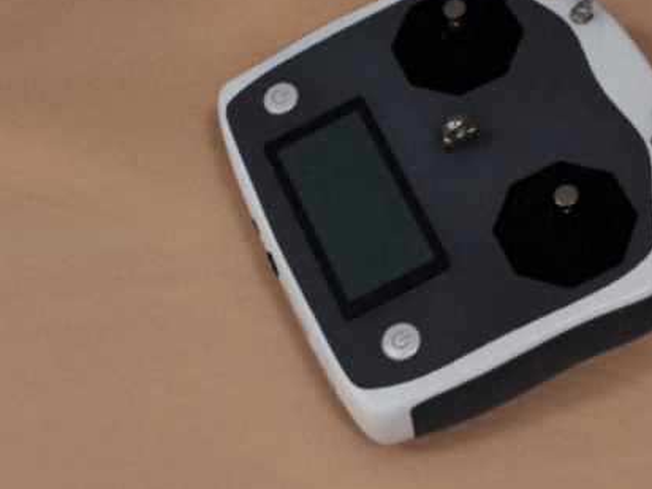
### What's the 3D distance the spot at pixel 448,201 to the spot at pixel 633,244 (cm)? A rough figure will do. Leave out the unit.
7

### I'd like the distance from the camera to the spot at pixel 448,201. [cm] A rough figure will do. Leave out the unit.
53

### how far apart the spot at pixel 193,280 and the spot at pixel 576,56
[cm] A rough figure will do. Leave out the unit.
18

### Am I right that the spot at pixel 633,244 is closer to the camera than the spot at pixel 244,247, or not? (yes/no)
yes

